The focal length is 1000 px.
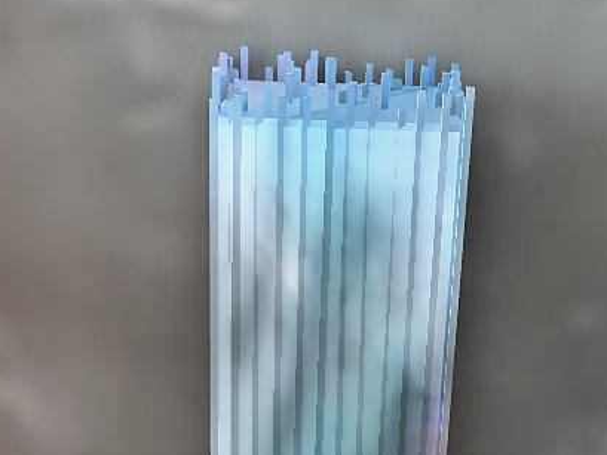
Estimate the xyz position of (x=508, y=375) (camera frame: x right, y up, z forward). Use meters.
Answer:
(0.025, -0.018, 0.122)

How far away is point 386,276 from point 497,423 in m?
0.035

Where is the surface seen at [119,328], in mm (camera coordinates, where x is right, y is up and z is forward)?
(-22, -12, 121)

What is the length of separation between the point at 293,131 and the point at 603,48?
3.8cm

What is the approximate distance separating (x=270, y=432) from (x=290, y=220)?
2.4 cm

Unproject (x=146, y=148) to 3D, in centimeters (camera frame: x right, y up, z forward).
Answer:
(-1.8, 0.9, 11.3)

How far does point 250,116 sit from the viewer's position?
0.095m

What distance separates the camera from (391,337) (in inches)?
4.01

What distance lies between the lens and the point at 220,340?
103 millimetres

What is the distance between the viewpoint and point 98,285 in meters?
0.119

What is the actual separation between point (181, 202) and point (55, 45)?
0.022 meters

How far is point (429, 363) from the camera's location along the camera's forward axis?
4.04 inches

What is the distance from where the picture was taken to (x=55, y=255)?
118 mm

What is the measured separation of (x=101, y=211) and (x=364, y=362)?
0.117ft

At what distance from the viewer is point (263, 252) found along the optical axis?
0.099m

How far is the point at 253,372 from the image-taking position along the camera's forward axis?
0.104m

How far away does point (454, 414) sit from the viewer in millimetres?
124
